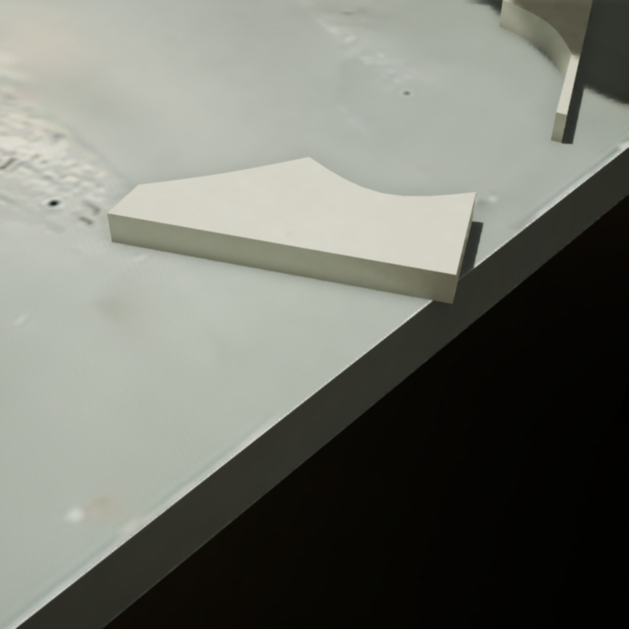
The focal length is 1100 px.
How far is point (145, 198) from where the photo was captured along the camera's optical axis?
0.26 meters

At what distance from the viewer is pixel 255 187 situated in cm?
26.6

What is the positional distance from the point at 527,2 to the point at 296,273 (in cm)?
13.2

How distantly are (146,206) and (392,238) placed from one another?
5.9 centimetres

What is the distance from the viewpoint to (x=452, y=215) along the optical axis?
0.26 metres

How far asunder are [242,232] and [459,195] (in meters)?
0.05

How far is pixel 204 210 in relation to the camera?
26.0 centimetres

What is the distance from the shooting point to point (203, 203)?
10.31 inches

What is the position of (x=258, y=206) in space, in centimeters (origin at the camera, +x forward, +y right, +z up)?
(26.1, -1.3, 2.6)

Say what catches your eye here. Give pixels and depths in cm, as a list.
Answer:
- white foam offcut (317, 225): 25.6 cm

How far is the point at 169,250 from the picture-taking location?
0.26 meters

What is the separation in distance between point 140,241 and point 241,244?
0.085 ft

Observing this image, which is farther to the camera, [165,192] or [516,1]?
[516,1]

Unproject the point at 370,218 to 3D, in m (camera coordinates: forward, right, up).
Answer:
(0.258, 0.013, 0.023)

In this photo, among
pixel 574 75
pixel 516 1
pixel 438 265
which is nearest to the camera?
pixel 438 265

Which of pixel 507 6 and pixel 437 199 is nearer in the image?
pixel 437 199

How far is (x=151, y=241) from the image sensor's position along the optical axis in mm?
262

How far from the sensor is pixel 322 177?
26.9cm
